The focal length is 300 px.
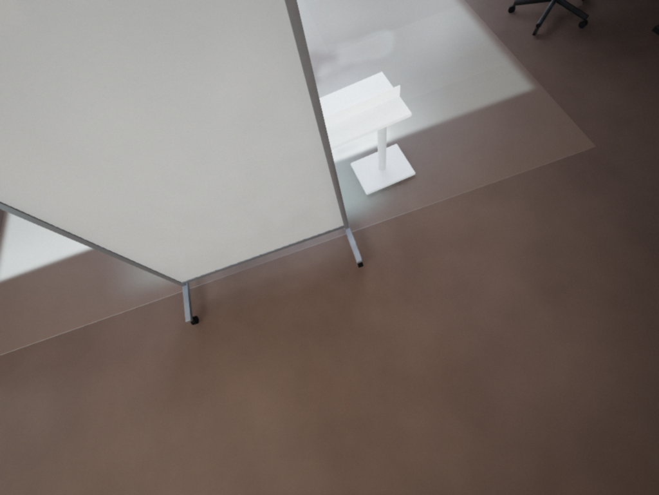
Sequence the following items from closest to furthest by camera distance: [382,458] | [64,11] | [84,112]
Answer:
[64,11] < [84,112] < [382,458]

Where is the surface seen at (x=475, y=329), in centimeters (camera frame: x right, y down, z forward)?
(87.0, 48.8, 177.8)

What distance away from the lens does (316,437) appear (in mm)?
1700

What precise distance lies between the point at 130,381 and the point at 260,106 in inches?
79.04

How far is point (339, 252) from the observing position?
6.916 feet

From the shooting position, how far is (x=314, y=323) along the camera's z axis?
194.8 centimetres

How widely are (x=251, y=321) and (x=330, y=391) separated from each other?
68.8 cm

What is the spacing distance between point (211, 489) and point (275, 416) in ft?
1.668

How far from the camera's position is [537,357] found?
5.492 ft

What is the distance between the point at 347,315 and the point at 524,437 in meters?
1.111

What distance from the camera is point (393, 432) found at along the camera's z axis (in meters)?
1.650

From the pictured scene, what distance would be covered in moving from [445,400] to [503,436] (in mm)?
312

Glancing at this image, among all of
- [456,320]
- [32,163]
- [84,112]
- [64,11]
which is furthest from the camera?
[456,320]

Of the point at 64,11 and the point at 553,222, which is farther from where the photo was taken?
the point at 553,222

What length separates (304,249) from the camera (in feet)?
7.092

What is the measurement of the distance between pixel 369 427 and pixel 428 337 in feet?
1.998

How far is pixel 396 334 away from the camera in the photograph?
1842 millimetres

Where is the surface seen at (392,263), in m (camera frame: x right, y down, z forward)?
(0.423, 0.106, 2.017)

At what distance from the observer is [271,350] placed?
6.326 ft

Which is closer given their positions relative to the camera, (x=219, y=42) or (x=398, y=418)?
(x=219, y=42)

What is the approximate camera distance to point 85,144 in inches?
38.52

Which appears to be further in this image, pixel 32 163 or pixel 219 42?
pixel 32 163

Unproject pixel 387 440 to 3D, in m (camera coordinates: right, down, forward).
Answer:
(0.319, 1.056, 1.640)
